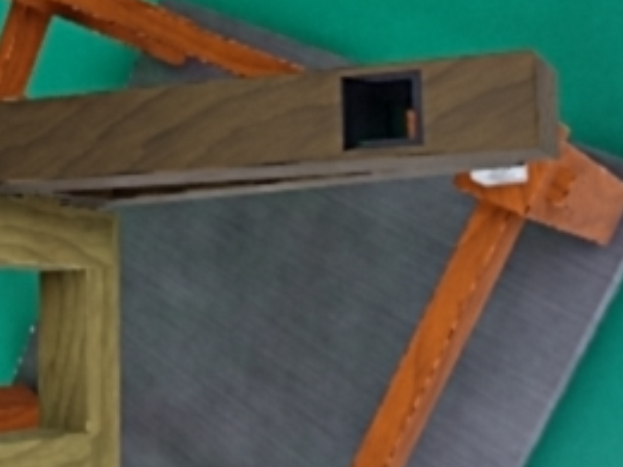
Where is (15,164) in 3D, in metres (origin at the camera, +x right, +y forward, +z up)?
(-0.048, 0.141, 0.011)

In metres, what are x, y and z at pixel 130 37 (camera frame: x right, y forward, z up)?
(-0.061, 0.294, 0.066)

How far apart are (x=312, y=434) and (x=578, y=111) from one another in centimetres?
12.5

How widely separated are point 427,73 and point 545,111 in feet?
0.06

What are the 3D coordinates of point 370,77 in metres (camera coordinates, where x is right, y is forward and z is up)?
(0.008, 0.133, 0.023)

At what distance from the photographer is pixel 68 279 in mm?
174

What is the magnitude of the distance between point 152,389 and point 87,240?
0.509 ft

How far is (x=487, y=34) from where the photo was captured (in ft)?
0.93

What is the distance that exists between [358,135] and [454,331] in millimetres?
71

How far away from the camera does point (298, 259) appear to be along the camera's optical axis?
0.29 meters

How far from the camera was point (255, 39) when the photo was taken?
30.9 centimetres

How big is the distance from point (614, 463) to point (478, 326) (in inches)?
1.98

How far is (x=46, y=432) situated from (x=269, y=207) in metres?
0.15

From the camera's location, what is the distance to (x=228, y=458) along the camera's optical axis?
0.30m

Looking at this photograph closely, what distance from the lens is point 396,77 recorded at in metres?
0.13

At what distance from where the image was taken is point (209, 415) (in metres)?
0.30

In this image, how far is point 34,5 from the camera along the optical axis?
0.26 metres

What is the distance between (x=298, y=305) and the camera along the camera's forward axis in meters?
0.29
